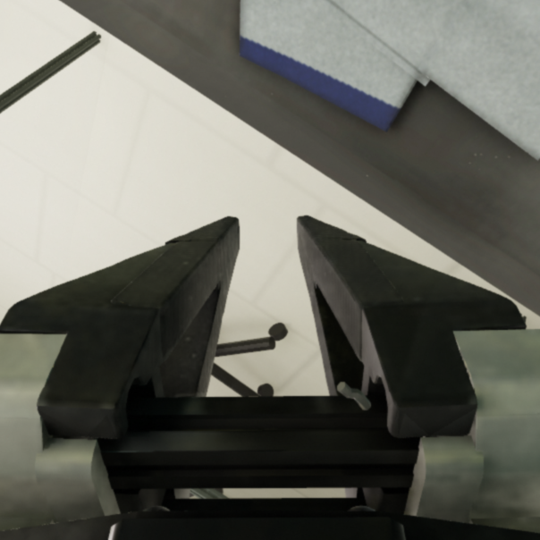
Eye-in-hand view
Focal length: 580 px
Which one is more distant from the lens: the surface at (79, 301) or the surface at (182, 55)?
The surface at (182, 55)
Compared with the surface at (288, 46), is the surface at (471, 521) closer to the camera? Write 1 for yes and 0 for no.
1
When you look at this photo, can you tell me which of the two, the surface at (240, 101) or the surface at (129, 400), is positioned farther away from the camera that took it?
The surface at (240, 101)
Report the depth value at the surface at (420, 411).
Roughly 7.7 cm
